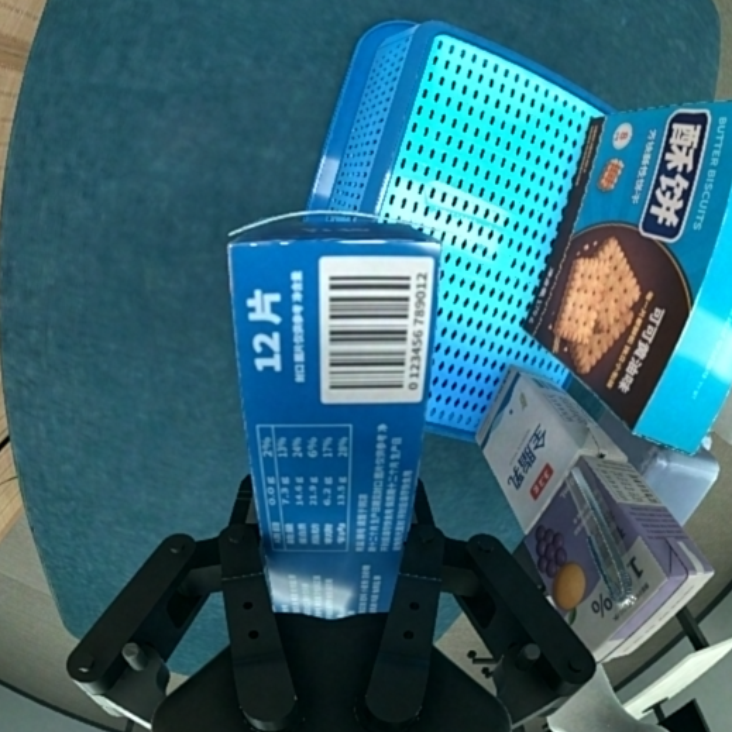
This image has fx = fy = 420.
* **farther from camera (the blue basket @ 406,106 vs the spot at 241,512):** The blue basket @ 406,106.
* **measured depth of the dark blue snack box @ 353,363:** 9.8 centimeters.
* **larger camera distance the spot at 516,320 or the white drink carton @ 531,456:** The spot at 516,320.
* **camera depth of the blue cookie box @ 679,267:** 14.2 centimeters.
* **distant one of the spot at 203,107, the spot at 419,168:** The spot at 203,107.
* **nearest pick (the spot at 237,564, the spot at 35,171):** The spot at 237,564.
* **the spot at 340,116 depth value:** 29.8 centimeters.
